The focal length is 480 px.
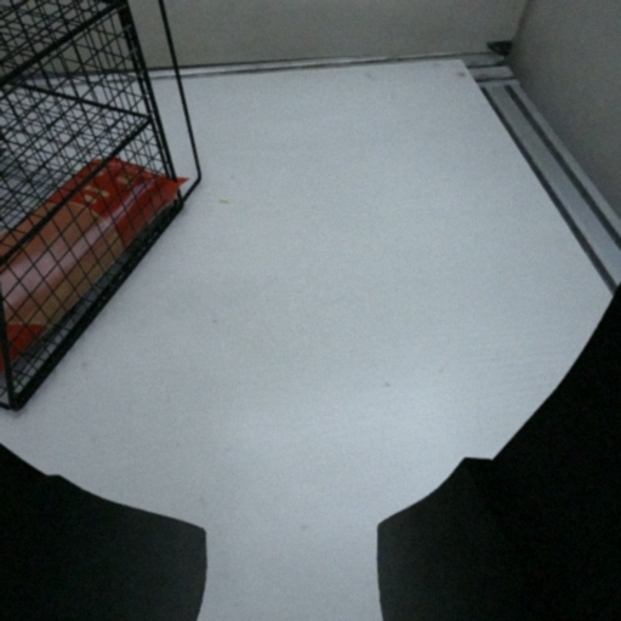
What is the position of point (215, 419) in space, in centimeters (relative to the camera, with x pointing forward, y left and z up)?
(29.3, 5.8, -6.6)

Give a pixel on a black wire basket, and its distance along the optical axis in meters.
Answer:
[87,317], 0.328 meters

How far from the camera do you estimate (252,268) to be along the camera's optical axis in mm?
363

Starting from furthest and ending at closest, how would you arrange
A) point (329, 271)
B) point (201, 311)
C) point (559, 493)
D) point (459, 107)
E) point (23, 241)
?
point (459, 107) > point (329, 271) > point (201, 311) > point (23, 241) > point (559, 493)

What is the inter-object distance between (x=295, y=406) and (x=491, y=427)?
0.119m

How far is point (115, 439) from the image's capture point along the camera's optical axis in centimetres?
28.5

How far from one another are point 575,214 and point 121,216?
1.236 feet

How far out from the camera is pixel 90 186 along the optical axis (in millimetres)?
361

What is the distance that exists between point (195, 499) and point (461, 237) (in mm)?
272

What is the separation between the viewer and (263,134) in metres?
0.463

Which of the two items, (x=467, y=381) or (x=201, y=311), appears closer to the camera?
(x=467, y=381)

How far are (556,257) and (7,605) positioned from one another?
39.9 cm

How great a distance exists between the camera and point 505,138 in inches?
18.08

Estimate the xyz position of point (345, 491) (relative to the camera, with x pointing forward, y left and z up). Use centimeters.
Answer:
(26.8, -1.9, -10.1)

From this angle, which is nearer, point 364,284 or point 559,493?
point 559,493

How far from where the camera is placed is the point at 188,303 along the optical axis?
1.128 ft

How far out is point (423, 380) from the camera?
12.14 inches

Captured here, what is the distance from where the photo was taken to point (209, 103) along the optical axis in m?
0.493
